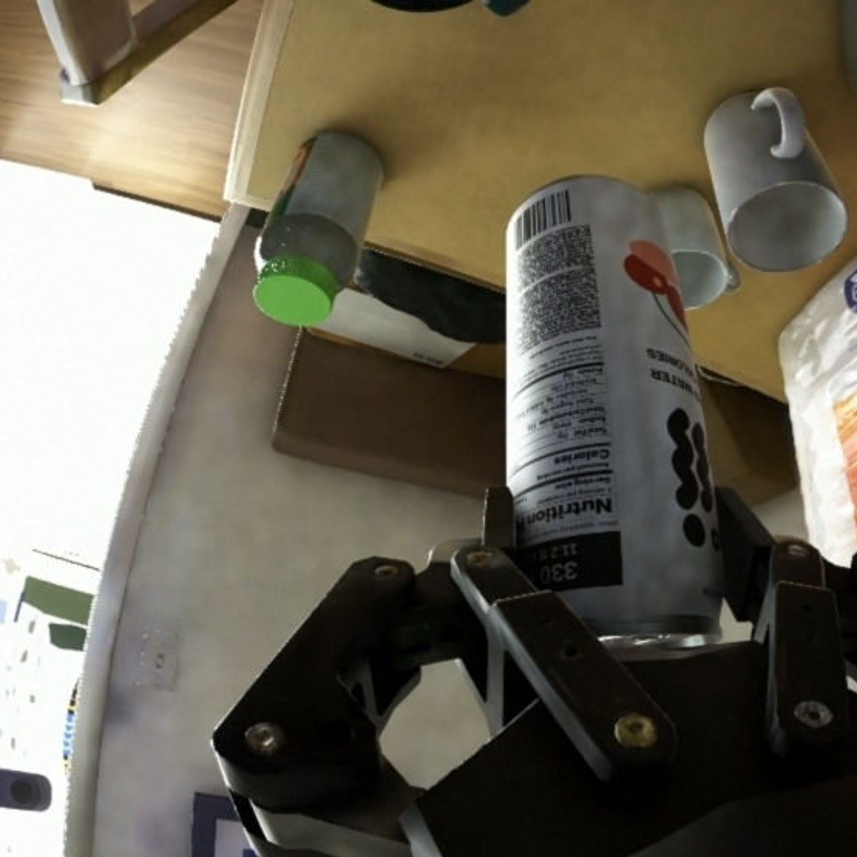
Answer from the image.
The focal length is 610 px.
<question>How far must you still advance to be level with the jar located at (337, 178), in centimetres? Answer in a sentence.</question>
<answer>The jar located at (337, 178) lies ahead of the gripper tips, along the gripper axis, by 30.5 cm.</answer>
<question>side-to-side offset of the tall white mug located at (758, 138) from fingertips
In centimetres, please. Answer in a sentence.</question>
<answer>The horizontal offset in the image from the tool tip to the tall white mug located at (758, 138) is 14.2 cm to the right.</answer>
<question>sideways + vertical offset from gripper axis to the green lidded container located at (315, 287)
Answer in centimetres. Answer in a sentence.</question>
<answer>The sideways and vertical offset from the gripper's axis to the green lidded container located at (315, 287) is 16.0 cm to the left and 4.7 cm up.</answer>
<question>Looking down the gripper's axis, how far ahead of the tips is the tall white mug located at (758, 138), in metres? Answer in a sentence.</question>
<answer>Along the gripper's pointing direction, the tall white mug located at (758, 138) lies ahead of the fingertips by 0.244 m.</answer>
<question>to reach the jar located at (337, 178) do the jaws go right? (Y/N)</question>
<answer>N</answer>
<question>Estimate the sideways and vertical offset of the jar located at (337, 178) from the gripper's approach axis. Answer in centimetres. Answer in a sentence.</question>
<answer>In the tool frame, pointing the fingers straight at the jar located at (337, 178) calls for a shift of 15.7 cm to the left and 12.8 cm up.</answer>
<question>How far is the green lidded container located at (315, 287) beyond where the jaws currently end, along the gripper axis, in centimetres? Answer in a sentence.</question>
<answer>The approach-axis offset between the TCP and the green lidded container located at (315, 287) is 25.0 cm.</answer>
